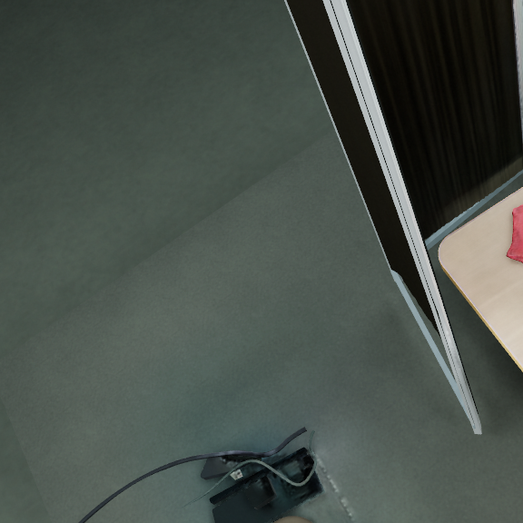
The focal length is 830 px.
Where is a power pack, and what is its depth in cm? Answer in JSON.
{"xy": [264, 485], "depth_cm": 218.0}
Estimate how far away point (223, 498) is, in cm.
224.0
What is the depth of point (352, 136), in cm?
166.4
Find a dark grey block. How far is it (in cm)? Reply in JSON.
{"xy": [225, 466], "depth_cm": 226.5}
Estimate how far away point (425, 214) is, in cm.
221.5
